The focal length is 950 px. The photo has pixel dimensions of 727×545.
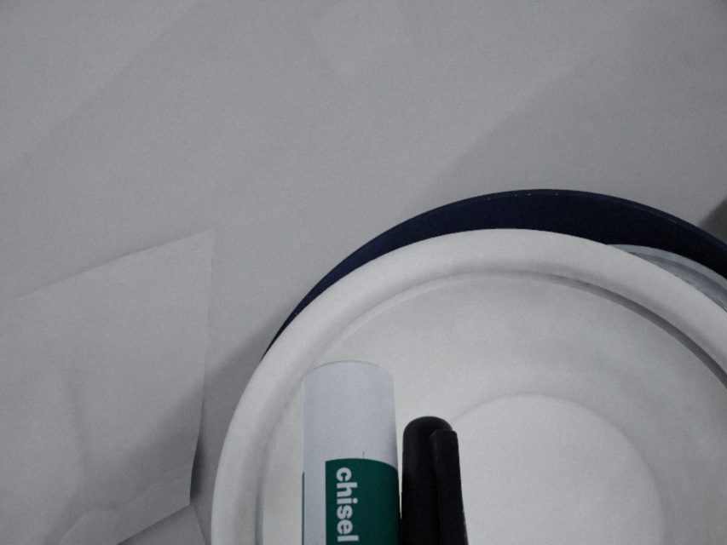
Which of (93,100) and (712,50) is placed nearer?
(712,50)

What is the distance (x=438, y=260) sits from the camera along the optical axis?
0.24m

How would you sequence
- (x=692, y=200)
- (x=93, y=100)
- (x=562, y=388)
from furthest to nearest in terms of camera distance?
(x=93, y=100) > (x=692, y=200) > (x=562, y=388)

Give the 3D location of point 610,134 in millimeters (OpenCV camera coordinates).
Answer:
(95, -53, 369)

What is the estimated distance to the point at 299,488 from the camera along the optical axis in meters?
0.27

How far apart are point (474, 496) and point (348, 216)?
14.8 centimetres

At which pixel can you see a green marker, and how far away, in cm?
[359,423], 16.7 cm

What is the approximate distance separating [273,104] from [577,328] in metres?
0.22

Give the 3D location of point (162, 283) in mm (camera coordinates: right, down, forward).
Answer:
(-87, 5, 412)

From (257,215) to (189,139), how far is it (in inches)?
2.33

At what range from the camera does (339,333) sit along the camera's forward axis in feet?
0.85

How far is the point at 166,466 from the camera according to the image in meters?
0.37

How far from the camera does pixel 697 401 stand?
24.8cm

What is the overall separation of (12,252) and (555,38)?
0.27 m

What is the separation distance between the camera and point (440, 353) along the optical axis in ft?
0.93

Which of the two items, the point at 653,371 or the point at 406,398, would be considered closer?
the point at 653,371

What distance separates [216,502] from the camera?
25.7 cm

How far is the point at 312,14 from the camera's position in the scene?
445mm
